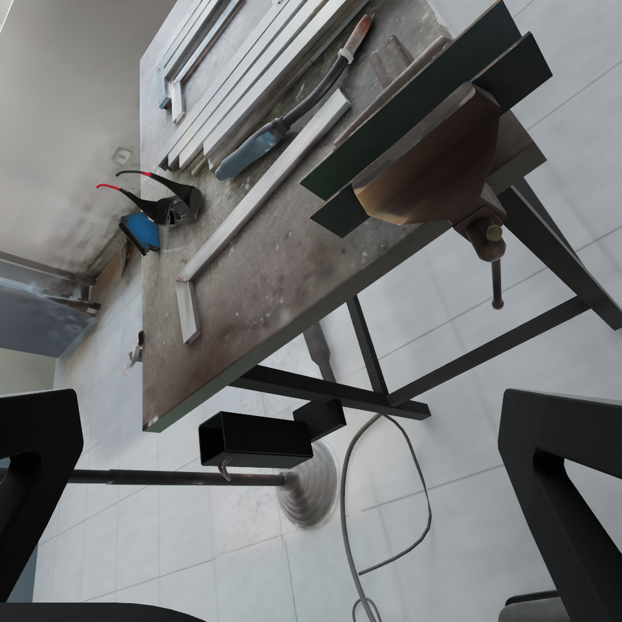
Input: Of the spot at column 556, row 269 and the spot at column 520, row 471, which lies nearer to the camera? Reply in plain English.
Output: In the comparison between the spot at column 556, row 269 and the spot at column 520, row 471, the closer to the camera is the spot at column 520, row 471.
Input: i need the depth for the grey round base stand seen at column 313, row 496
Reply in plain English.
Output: The depth of the grey round base stand seen at column 313, row 496 is 160.4 centimetres.
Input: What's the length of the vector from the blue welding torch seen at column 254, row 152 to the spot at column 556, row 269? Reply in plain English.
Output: The 3D distance between the blue welding torch seen at column 254, row 152 and the spot at column 556, row 269 comes to 57.0 centimetres.
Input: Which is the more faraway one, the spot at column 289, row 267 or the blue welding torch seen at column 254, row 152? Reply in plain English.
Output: Depth comparison of the spot at column 289, row 267 and the blue welding torch seen at column 254, row 152: the farther is the blue welding torch seen at column 254, row 152.
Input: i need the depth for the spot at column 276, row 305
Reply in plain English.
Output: From where the picture was taken, the spot at column 276, row 305 is about 62.7 centimetres away.
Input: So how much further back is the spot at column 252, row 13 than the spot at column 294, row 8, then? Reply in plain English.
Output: Depth-wise, the spot at column 252, row 13 exceeds the spot at column 294, row 8 by 18.4 centimetres.
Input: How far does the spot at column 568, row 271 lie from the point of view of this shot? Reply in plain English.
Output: From the viewpoint of this photo, the spot at column 568, row 271 is 82.5 centimetres away.
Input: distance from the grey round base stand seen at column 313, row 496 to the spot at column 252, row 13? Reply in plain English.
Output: The real-world distance between the grey round base stand seen at column 313, row 496 and the spot at column 252, row 13 is approximately 144.6 centimetres.
